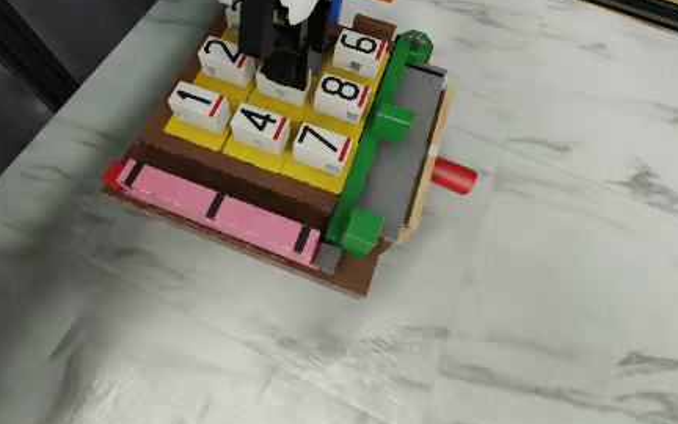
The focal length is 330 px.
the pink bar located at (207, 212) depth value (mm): 204
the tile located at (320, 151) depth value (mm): 229
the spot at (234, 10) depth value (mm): 260
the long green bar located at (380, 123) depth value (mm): 250
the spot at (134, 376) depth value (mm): 264
